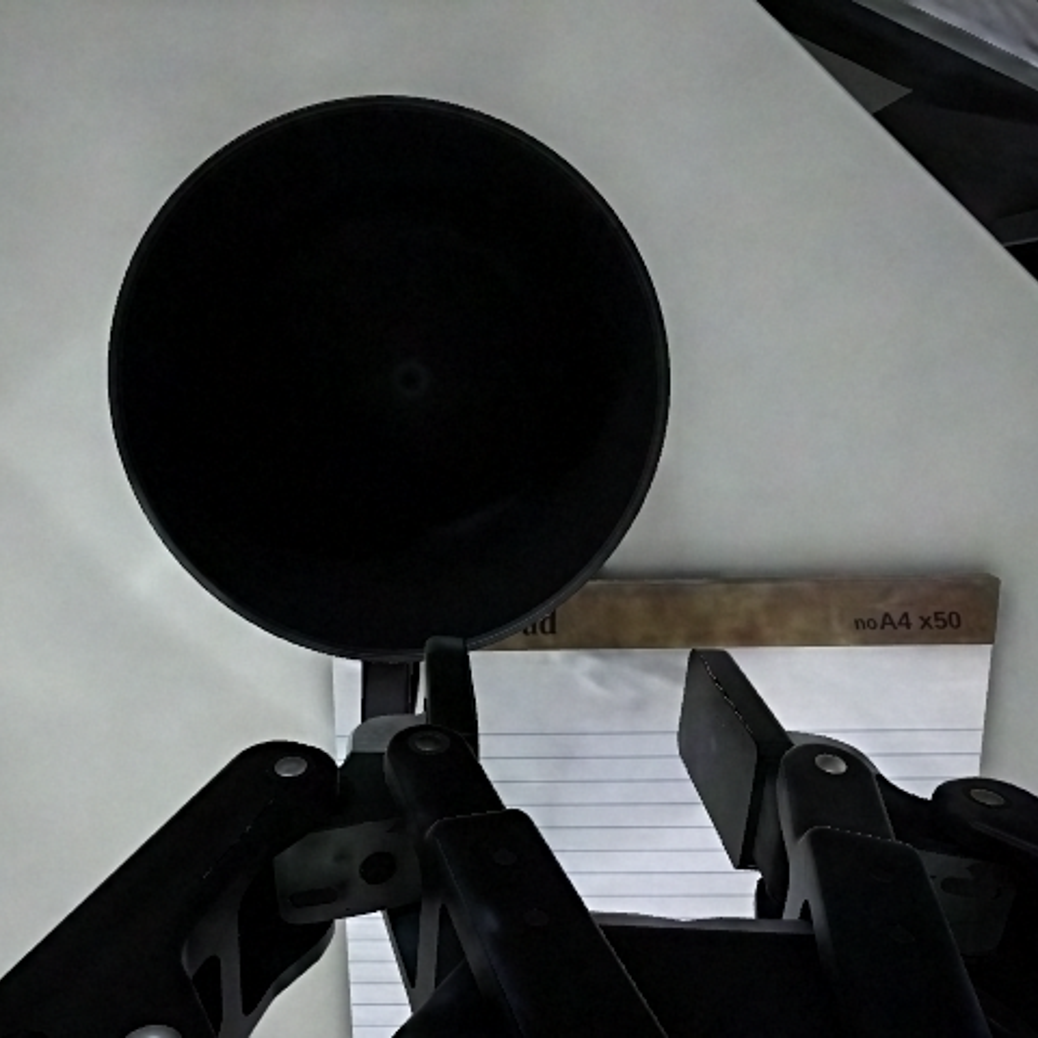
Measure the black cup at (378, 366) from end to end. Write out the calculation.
Real span ≈ 13.0 cm
Edges: (188, 176), (590, 578)
Span in the image = sqrt((590 - 188)^2 + (578 - 176)^2) = 569 px
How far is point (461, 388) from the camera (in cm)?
28.6
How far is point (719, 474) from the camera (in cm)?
29.0
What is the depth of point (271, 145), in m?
0.20
